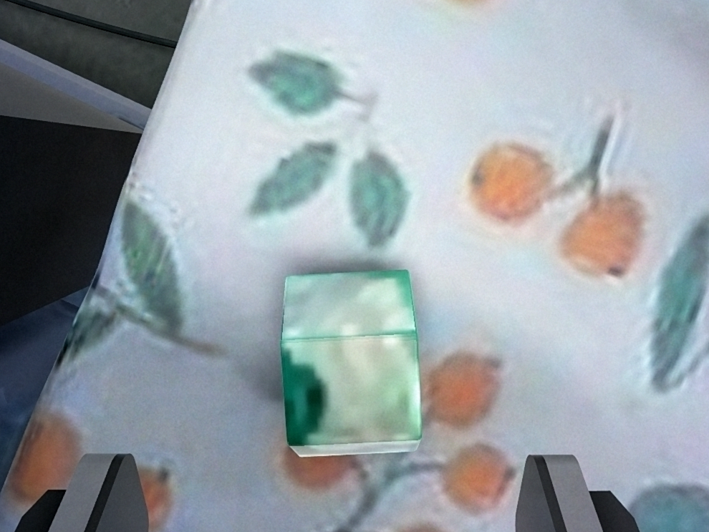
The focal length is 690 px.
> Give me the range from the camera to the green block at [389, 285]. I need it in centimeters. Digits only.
16.8
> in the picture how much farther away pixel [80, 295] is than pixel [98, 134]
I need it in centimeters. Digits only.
15.2
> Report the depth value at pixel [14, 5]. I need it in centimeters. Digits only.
90.1
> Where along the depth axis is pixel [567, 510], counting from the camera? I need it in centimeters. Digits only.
9.9
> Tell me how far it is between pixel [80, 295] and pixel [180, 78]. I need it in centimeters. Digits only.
46.8
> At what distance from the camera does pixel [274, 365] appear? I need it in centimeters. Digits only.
19.9
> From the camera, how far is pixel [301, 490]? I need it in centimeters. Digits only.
20.5
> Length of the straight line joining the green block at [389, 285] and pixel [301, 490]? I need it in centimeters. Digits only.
7.6
